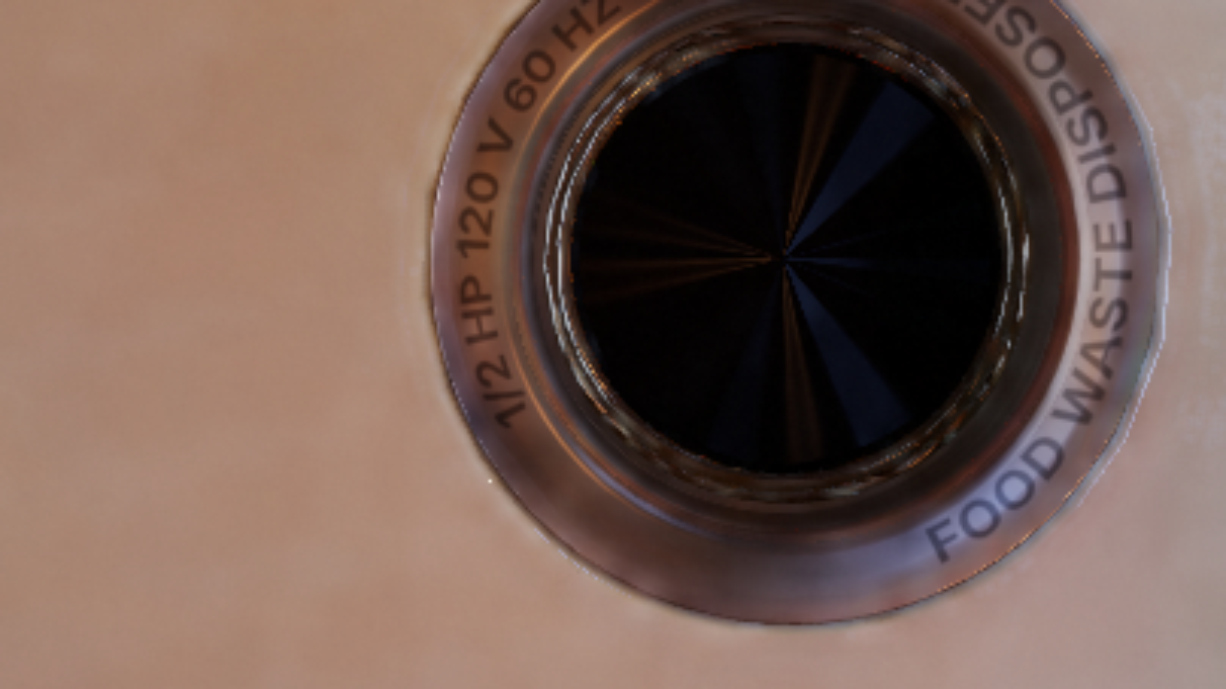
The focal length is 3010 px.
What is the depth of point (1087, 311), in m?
0.473
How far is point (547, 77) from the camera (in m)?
0.473
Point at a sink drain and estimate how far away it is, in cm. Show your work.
Pixel: (930, 259)
Edges: (431, 259), (1159, 259)
Apparent size = 1159 - 431 = 728 px
Actual size ~ 11.4 cm
Depth = focal length * actual size / apparent size = 3010 * 11.4 / 728 = 47.1 cm
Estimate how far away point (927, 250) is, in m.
0.520
